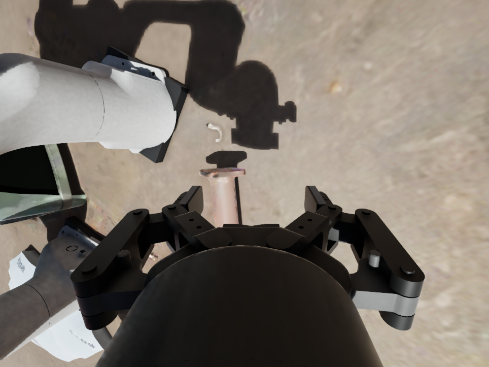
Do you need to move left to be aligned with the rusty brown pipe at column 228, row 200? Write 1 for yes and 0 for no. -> 1
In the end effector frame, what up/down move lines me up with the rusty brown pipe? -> The gripper's vertical error to the rusty brown pipe, expressed in its own frame, is 3.5 in down.
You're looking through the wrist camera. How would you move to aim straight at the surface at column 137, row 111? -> To line the gripper up with the surface at column 137, row 111, it should move 8.0 in to the left and 2.2 in up.
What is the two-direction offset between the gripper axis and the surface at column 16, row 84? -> The in-plane displacement from the gripper axis to the surface at column 16, row 84 amounts to 10.2 in to the left and 3.6 in up.
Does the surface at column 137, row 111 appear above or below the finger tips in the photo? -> In the photo, the surface at column 137, row 111 is above the finger tips.
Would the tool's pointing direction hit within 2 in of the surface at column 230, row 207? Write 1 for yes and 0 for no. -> 0
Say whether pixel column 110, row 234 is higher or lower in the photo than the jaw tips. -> Pixel column 110, row 234 is lower in the photo.
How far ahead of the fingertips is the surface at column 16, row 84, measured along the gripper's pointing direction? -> The along-axis distance from the fingertips to the surface at column 16, row 84 works out to 3.5 in.
